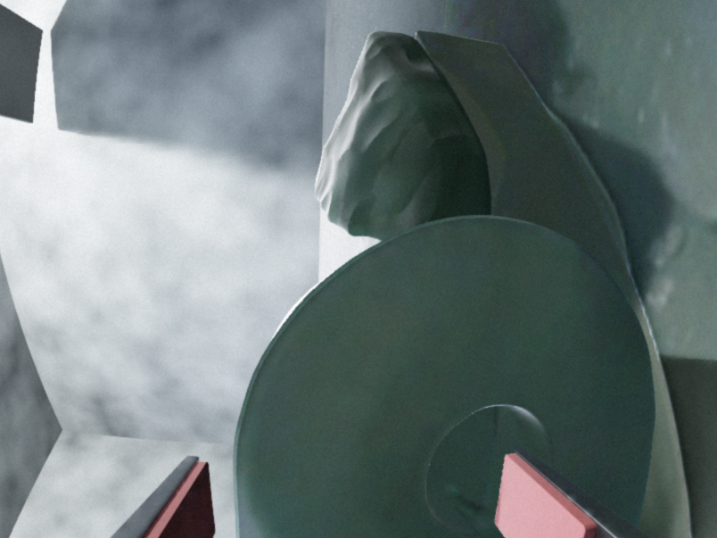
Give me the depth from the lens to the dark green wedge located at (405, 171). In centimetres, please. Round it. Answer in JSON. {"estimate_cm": 30}
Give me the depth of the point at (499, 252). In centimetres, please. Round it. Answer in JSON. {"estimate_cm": 12}
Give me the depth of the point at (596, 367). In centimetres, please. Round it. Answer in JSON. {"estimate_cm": 12}
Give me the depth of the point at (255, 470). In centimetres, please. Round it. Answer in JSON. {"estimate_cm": 10}
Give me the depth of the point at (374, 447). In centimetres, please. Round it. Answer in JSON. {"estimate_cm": 11}
